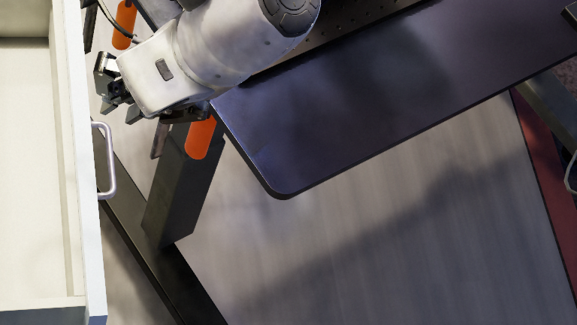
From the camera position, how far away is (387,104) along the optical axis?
142.5cm

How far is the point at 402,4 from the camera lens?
4.910ft

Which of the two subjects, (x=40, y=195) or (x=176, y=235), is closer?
(x=40, y=195)

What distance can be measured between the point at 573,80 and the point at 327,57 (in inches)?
50.18

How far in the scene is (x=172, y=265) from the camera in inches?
77.97

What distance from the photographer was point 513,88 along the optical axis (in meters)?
2.51

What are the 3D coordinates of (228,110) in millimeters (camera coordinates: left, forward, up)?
(73, 1361, 64)

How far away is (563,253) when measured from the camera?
2.30 m

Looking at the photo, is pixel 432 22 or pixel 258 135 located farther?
pixel 432 22

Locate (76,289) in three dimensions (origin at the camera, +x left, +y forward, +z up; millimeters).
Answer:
(228, 1199, -136)

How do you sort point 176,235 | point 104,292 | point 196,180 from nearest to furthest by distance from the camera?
1. point 104,292
2. point 196,180
3. point 176,235

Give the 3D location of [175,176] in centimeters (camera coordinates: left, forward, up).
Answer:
(18.1, 178.6, -2.2)

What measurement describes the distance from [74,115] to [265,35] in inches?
15.80

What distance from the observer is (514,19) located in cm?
155.7

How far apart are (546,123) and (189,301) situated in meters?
0.90

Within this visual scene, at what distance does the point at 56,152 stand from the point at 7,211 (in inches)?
4.06

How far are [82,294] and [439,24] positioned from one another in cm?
62.7

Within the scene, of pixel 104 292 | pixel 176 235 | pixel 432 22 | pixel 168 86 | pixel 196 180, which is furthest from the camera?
pixel 176 235

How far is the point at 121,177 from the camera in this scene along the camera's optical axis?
2.05 m

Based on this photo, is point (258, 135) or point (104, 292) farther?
point (258, 135)

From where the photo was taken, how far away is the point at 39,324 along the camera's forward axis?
3.984 ft

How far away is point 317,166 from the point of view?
4.429 feet

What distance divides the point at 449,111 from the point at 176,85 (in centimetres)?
51.1
